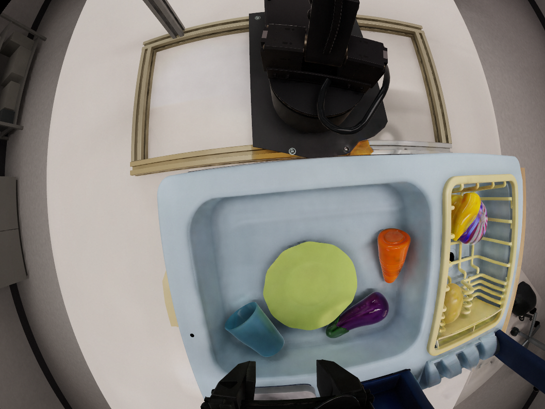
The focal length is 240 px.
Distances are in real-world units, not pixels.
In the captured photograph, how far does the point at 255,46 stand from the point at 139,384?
2.144ft

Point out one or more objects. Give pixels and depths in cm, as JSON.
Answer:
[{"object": "purple eggplant", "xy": [373, 302], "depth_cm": 18.1}, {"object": "yellow dish rack", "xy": [482, 317], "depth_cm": 15.1}, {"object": "blue cup", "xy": [267, 345], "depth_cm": 18.0}, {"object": "lime green plate", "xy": [315, 287], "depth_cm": 20.4}, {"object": "orange carrot", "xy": [397, 246], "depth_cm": 17.2}]

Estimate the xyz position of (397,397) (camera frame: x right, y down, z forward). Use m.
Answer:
(0.114, 0.177, 0.142)

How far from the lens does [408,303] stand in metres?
0.180

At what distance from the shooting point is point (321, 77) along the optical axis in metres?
0.187

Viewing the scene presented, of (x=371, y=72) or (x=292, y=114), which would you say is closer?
(x=371, y=72)

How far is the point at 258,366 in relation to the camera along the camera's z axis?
0.180m

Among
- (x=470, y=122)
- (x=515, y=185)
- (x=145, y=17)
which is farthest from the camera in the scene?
(x=145, y=17)

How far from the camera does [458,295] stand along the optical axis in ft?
0.507

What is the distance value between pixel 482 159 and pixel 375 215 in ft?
0.381

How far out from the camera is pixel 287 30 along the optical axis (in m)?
0.153

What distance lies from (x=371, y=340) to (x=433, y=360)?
69 millimetres

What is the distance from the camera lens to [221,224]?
208mm

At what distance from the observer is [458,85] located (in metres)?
0.276

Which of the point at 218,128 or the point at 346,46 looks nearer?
the point at 346,46

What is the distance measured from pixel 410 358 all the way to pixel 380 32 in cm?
44.2

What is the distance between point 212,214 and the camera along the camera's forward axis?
0.201 m

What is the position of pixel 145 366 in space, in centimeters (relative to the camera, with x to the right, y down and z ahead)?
(-25.0, 30.9, 33.3)
